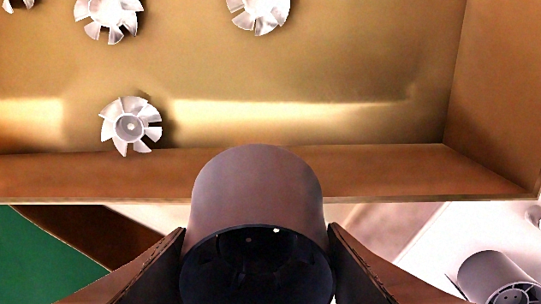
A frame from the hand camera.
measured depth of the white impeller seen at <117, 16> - 0.273 metres.
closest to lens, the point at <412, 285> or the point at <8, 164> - The point at <412, 285>.
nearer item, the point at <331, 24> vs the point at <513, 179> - The point at <513, 179>.
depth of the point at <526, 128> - 0.229 metres.
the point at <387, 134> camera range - 0.319 metres.
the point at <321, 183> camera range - 0.243 metres.
